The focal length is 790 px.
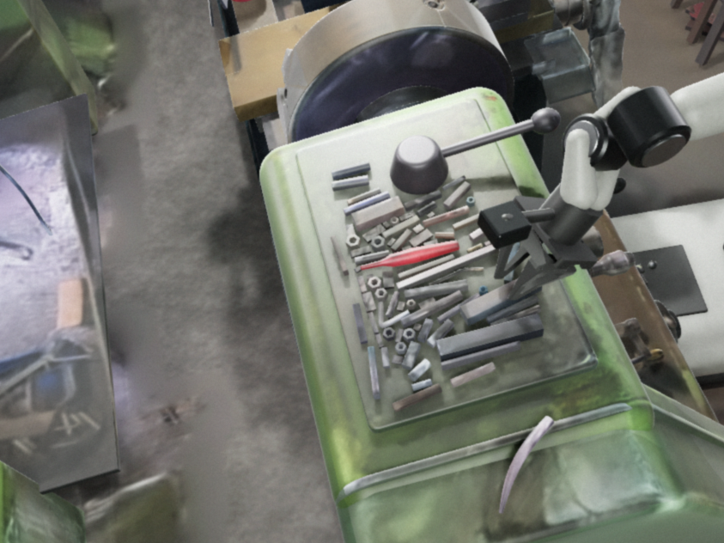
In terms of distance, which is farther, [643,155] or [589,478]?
[589,478]

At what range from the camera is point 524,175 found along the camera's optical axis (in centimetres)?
108.0

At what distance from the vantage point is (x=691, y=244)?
2.042m

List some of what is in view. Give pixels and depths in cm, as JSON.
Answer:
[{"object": "headstock lever", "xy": [424, 162], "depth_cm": 104.0}, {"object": "rectangular metal block", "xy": [391, 205], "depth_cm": 105.1}]

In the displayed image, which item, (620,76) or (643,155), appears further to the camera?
(620,76)

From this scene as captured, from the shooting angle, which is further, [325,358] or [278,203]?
[278,203]

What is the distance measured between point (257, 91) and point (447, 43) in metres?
0.532

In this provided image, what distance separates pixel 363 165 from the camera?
1099 mm

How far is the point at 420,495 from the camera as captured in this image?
2.872 ft

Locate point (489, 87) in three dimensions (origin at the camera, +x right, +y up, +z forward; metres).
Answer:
(0.215, 0.310, 1.340)

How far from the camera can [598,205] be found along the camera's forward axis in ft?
2.802

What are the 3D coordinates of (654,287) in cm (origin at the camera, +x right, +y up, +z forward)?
(73.1, -4.0, 198.4)

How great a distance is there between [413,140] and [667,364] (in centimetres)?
59.3

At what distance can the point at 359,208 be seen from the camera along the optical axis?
1.066m

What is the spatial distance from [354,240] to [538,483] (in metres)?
0.388

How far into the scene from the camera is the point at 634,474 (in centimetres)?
85.5

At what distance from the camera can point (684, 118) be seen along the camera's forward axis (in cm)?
78.7

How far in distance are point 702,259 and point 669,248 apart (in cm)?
8.3
